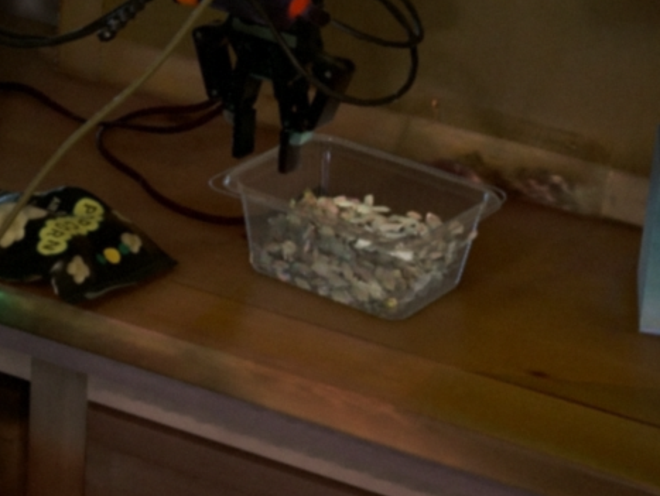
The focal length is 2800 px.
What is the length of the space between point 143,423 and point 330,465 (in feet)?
0.531

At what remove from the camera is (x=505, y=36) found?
230.9cm

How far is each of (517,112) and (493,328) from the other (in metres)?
0.265

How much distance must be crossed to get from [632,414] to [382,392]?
0.181 m

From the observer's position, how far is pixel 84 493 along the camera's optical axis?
7.290ft

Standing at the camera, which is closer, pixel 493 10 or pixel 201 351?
pixel 201 351

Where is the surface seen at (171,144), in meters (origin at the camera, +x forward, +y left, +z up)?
(2.396, 0.136, 0.088)

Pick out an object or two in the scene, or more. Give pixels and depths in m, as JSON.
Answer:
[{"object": "power cord", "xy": [132, 174], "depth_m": 2.325}, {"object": "black popcorn bag", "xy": [85, 240], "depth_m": 2.124}]

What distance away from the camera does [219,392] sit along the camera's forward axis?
206.5cm

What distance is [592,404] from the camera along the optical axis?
2.028 metres

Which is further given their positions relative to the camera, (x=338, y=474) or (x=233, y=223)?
(x=233, y=223)

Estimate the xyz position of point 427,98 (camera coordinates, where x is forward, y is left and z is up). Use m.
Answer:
(2.359, -0.082, 0.126)

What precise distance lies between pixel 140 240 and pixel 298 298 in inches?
5.18

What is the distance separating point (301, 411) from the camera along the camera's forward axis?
2.036 m

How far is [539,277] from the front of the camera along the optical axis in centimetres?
221.3

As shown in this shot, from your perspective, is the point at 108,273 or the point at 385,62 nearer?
the point at 108,273

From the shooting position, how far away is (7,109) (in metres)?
2.439

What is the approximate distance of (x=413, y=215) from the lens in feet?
7.207
